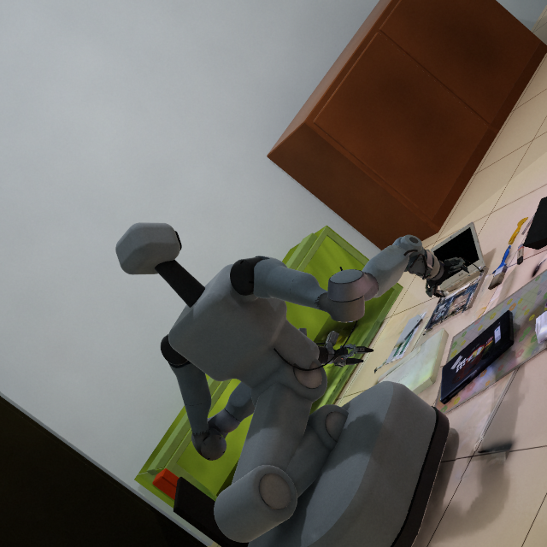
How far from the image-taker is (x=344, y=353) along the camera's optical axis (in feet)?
10.862

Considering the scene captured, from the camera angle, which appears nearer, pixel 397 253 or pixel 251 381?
pixel 397 253

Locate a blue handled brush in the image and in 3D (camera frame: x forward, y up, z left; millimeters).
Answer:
(494,284), at (3408, -35, -732)

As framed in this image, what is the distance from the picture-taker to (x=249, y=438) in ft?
9.410

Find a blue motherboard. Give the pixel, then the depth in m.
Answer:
(439,309), 3.674 m

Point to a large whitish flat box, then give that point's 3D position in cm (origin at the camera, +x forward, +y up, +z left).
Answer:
(419, 360), at (348.1, -29.4, -49.3)

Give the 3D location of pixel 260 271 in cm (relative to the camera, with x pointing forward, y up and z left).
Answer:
(277.8, 0.6, 3.6)

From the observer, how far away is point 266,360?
2933 mm

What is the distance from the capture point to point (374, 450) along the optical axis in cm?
268.1

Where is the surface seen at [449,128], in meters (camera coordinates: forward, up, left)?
(4.530, 0.638, -0.777)

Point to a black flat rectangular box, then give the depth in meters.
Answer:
(467, 369), 3.090 meters

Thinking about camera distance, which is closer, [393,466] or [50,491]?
[393,466]

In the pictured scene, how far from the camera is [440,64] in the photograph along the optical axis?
459.6 centimetres

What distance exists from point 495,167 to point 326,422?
1859mm

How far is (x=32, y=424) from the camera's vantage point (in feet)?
13.059

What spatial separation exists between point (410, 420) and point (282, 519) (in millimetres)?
447

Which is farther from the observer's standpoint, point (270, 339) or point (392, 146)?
point (392, 146)

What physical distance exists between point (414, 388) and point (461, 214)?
117.0 centimetres

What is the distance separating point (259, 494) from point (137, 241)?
30.98 inches

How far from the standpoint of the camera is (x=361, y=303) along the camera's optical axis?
2584mm

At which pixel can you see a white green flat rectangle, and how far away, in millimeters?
(404,345), 3777 millimeters

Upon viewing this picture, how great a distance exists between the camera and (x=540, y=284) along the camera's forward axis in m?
3.106
